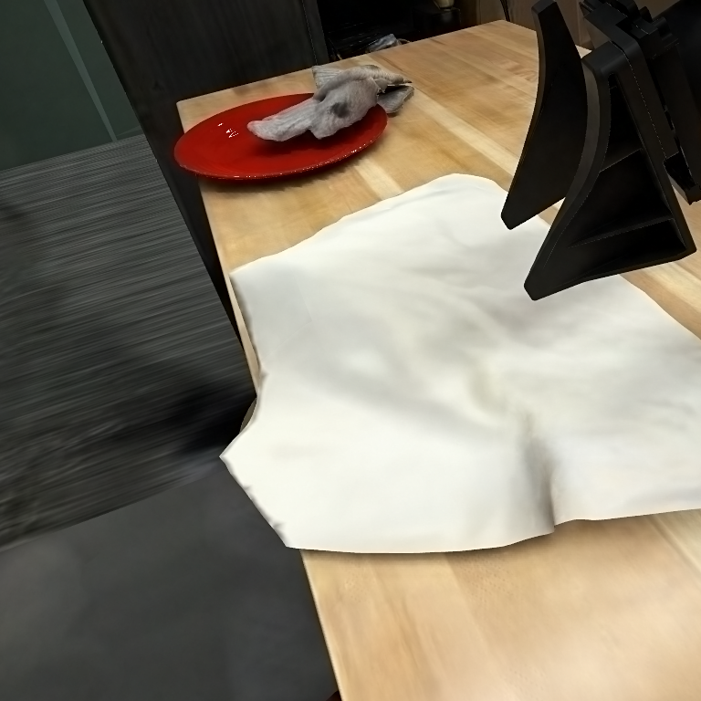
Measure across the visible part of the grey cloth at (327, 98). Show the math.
Real size ≈ 19.7 cm
Edge pixels: (248, 129), (395, 73)
Size in the image = √((395 − 248)² + (129 − 73)²) = 157 px
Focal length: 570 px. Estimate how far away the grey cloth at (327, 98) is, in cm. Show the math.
Distance from the camera = focal length × real size ÷ size in the image = 570 × 19.7 ÷ 157 = 71.5 cm
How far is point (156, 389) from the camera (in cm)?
199.2
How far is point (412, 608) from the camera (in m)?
0.27
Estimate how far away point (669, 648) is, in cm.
24.6
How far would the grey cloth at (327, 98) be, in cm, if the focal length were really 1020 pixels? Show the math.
Distance from the camera = focal length × real size ÷ size in the image = 1020 × 19.7 ÷ 157 = 128.0 cm
